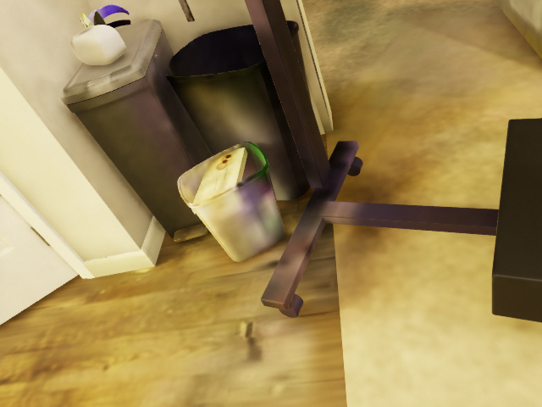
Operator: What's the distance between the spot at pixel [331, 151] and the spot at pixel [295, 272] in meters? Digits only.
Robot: 0.66
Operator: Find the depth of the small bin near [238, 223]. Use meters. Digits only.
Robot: 1.27
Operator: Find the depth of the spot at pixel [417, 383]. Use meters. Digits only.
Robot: 0.94
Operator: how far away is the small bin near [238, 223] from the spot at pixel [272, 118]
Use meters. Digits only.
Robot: 0.32
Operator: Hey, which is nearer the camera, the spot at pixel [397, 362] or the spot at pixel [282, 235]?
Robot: spot at pixel [397, 362]
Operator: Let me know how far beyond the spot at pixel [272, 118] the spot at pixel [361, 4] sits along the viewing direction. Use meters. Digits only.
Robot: 1.34
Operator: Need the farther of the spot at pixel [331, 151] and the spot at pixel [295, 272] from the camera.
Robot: spot at pixel [331, 151]
